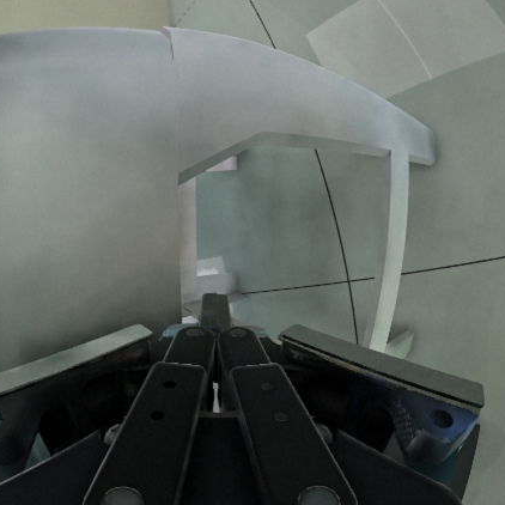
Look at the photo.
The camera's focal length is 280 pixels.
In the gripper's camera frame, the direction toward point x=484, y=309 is down.
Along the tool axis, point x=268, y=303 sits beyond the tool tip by 0.379 m.
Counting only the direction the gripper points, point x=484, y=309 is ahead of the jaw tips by 0.088 m.
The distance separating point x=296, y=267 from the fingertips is 0.368 m.
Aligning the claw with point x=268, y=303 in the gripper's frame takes 0.106 m right and 0.149 m down.
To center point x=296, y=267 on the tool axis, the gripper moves 0.141 m right and 0.065 m down.
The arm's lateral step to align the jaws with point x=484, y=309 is 0.330 m right.
